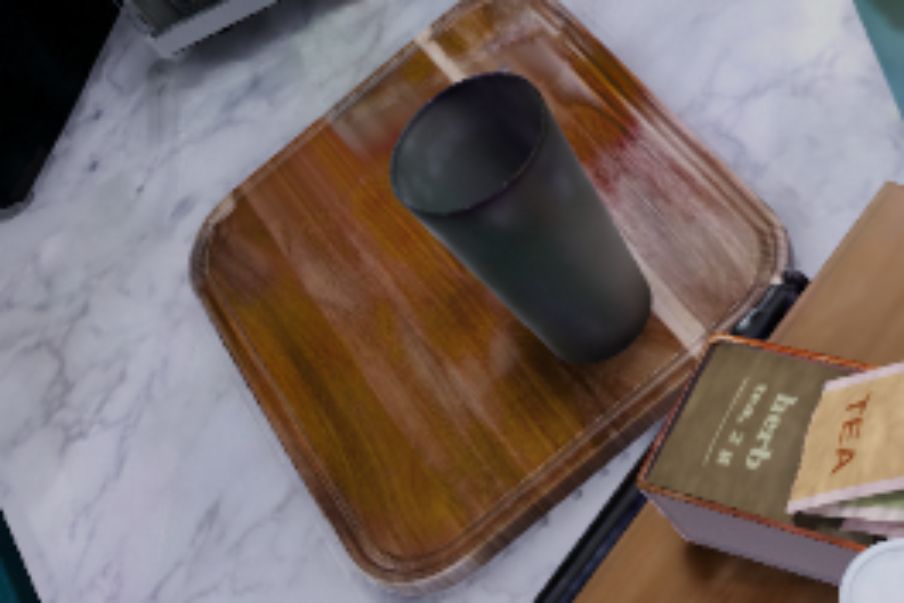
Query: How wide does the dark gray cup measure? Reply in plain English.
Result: About 3 inches.
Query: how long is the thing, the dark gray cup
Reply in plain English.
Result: I'd say 7 inches.
